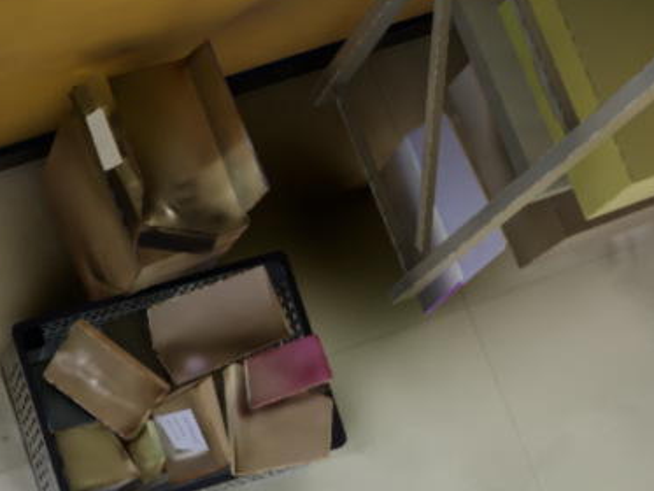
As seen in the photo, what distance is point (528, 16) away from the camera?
2.94m

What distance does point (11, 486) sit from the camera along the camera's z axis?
3606 millimetres

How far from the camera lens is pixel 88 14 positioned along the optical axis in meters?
3.10

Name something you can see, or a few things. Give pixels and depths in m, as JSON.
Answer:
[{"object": "yellowish parcel", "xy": [100, 453], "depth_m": 3.381}]

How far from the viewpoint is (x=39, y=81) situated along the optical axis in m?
3.34

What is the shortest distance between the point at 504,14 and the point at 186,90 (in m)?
0.52

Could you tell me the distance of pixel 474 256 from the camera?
3.61 meters

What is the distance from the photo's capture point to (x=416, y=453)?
3784 millimetres

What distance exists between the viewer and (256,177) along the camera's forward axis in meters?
3.19

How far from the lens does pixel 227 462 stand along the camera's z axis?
3.33 metres

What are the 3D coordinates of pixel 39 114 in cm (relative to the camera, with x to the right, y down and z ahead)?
(-48.8, -22.2, 353.0)

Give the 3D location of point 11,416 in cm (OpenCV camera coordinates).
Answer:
(-55.5, 30.0, 363.5)
